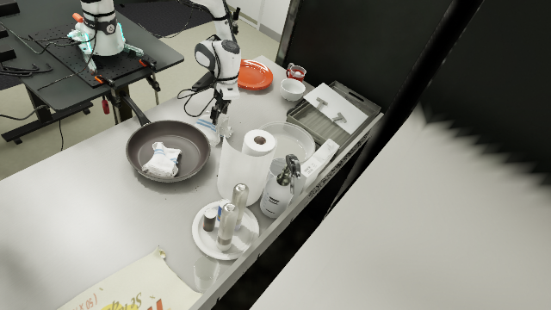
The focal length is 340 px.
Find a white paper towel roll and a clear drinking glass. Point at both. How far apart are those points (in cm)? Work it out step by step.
White paper towel roll: pixel (256, 152), depth ≈ 108.6 cm
Clear drinking glass: pixel (203, 267), depth ≈ 101.7 cm
Gap in the image plane ≈ 38.1 cm
Depth gap = 108.6 - 101.7 = 6.9 cm
Distance = sqrt(gap in the image plane^2 + depth gap^2) = sqrt(38.1^2 + 6.9^2) = 38.7 cm
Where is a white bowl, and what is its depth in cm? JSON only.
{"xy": [293, 88], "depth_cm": 180.5}
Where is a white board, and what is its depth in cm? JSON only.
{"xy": [329, 97], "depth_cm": 172.5}
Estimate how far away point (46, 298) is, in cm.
92.4
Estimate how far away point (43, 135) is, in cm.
242.5
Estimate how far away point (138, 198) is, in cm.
119.2
